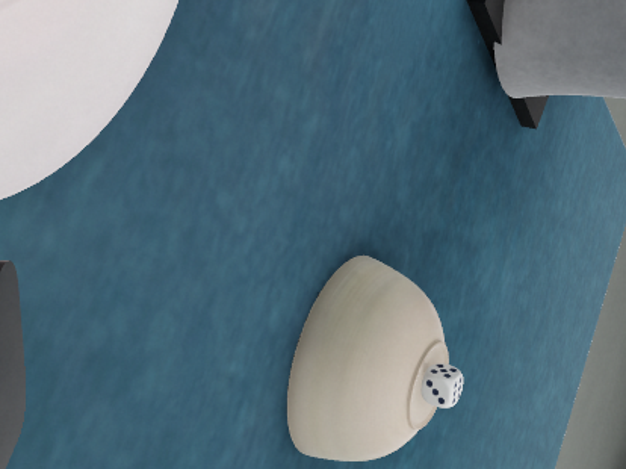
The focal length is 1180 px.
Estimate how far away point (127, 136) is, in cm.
45.8
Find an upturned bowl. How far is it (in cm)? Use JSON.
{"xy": [357, 382], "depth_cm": 61.0}
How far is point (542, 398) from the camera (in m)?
1.075
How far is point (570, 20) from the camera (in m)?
0.739
